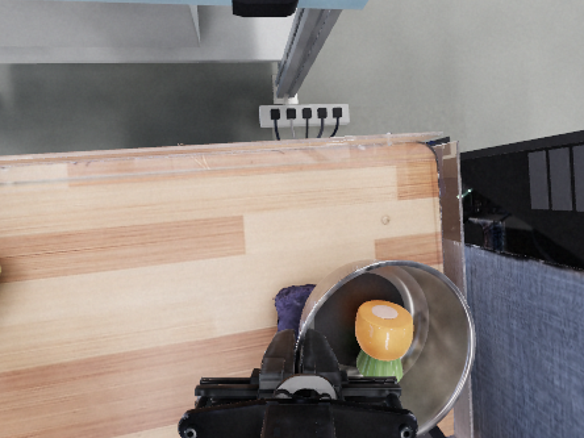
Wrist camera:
Of point [338, 384] and the orange vegetable at [383, 320], the one with the larger depth is the orange vegetable at [383, 320].
Of the two, point [384, 12] and point [62, 61], the farther is point [384, 12].
Of point [511, 58] and point [20, 101], the more distant from the viewpoint is point [511, 58].
The 3D distance between point [384, 12] and the orange vegetable at [383, 320] comes to 85 cm.
Measured point to point, point [493, 140] and point [62, 61] are 101 cm apart.
Point [493, 140] is at a depth of 85 cm.
The estimated depth of point [251, 88] from the camera is 74 cm.
The straight-line distance between point [20, 101] and point [511, 58] is 123 cm.
